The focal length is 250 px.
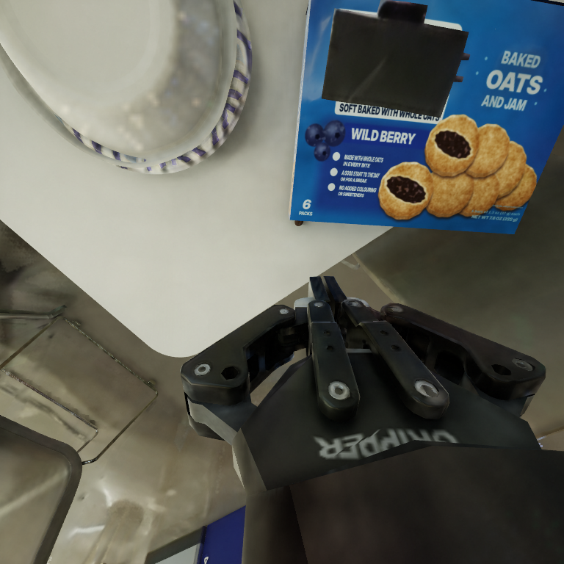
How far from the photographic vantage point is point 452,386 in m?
0.082

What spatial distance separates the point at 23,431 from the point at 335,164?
3.984ft

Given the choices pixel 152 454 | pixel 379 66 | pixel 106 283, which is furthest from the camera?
pixel 152 454

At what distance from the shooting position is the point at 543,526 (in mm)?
29

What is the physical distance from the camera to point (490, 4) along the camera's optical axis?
0.154 m

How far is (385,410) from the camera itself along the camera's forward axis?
0.235 ft

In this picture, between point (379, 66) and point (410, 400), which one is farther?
point (379, 66)

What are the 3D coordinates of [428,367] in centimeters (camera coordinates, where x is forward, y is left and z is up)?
(11.1, -6.6, -3.8)

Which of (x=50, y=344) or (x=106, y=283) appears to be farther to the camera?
(x=50, y=344)

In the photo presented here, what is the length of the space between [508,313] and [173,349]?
0.480 m

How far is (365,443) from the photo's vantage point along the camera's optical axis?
63mm

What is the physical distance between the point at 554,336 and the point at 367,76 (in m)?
0.408

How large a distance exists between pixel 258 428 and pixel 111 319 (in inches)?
52.12

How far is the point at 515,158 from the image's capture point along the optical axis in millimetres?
191

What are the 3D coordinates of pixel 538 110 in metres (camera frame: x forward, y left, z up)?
(0.179, -0.186, 0.124)

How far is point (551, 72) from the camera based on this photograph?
170 mm

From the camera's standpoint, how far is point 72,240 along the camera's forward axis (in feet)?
0.787
